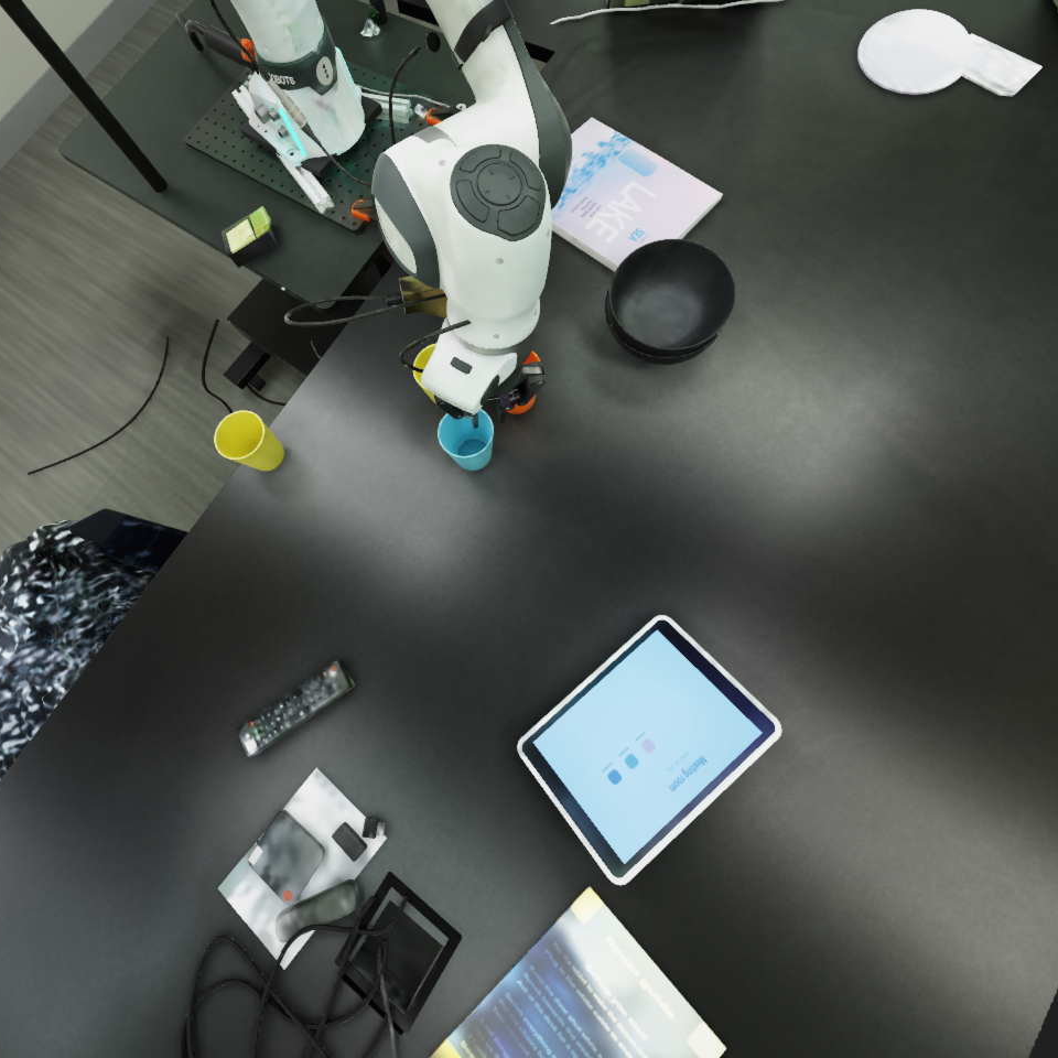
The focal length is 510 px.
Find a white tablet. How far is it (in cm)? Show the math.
Position in the image: (668, 695)
Edges: (565, 819), (723, 667)
Apparent size = √((723 - 565)² + (819 - 667)²) = 219 px
True size ≈ 26.0 cm
Distance = focal length · true size / apparent size = 510 · 26.0 / 219 = 60.5 cm
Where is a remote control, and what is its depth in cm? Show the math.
Position in the image: (266, 735)
Edges: (242, 744), (348, 672)
Apparent size = √((348 - 242)² + (744 - 672)²) = 128 px
True size ≈ 17.0 cm
Distance = focal length · true size / apparent size = 510 · 17.0 / 128 = 67.7 cm
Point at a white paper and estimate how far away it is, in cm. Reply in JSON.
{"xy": [320, 807], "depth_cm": 69.0}
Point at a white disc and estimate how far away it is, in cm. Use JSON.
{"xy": [942, 54], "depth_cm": 84.9}
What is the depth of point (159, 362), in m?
1.82
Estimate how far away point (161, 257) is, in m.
1.94
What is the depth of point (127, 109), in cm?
105.2
